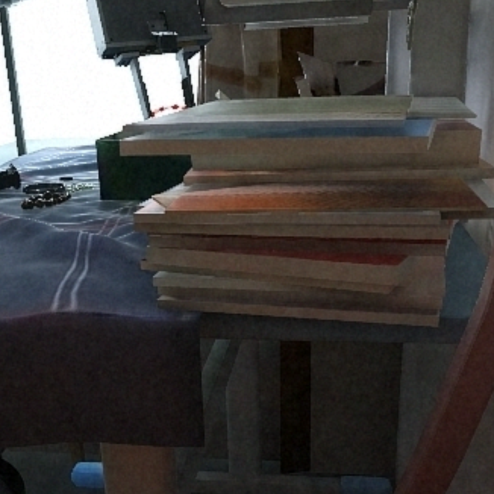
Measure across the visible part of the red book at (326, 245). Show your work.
Physical span ≈ 20.1 cm
Edges: (148, 242), (448, 248)
Span in pixels = √((448 − 148)² + (248 − 242)²) = 300 px
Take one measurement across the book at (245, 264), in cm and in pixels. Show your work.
Physical span ≈ 18.4 cm
Edges: (145, 261), (410, 270)
Span in pixels = √((410 − 145)² + (270 − 261)²) = 265 px
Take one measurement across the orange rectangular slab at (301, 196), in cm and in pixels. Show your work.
Physical span ≈ 21.8 cm
Edges: (154, 200), (477, 193)
Span in pixels = √((477 − 154)² + (200 − 193)²) = 323 px
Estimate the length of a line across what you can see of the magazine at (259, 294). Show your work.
Physical span ≈ 19.5 cm
Edges: (157, 290), (442, 303)
Span in pixels = √((442 − 157)² + (303 − 290)²) = 285 px
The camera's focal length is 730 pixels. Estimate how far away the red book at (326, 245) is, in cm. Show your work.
Distance from the camera = focal length × physical span / span in pixels = 730 × 20.1 / 300 = 48.9 cm
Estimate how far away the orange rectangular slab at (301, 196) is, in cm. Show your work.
Distance from the camera = focal length × physical span / span in pixels = 730 × 21.8 / 323 = 49.3 cm
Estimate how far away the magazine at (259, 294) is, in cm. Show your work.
Distance from the camera = focal length × physical span / span in pixels = 730 × 19.5 / 285 = 49.9 cm
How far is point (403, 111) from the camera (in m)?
0.510
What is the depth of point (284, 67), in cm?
133.9
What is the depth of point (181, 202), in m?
0.508
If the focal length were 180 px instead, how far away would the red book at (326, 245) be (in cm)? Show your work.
Distance from the camera = focal length × physical span / span in pixels = 180 × 20.1 / 300 = 12.1 cm
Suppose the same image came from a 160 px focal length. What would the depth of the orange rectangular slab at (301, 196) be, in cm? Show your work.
Distance from the camera = focal length × physical span / span in pixels = 160 × 21.8 / 323 = 10.8 cm
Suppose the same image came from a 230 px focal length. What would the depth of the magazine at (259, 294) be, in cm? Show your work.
Distance from the camera = focal length × physical span / span in pixels = 230 × 19.5 / 285 = 15.7 cm
